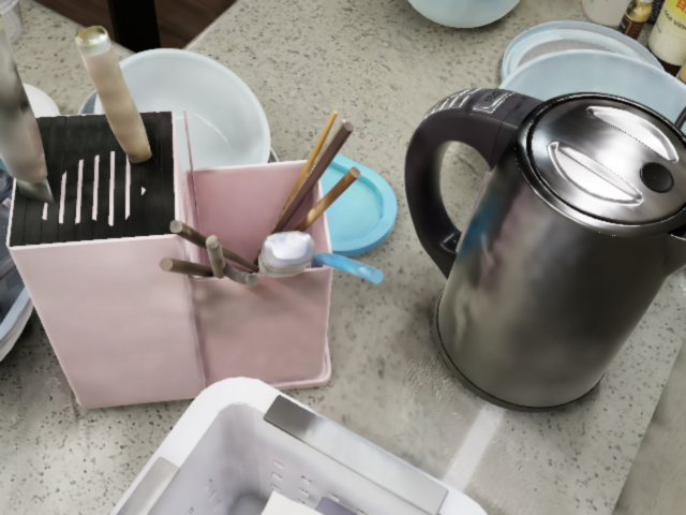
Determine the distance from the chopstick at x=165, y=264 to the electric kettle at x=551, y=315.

264 millimetres

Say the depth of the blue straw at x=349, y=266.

494 millimetres

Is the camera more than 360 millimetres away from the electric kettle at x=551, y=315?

yes

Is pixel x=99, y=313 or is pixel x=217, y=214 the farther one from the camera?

pixel x=217, y=214

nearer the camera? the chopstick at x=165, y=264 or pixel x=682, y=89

the chopstick at x=165, y=264

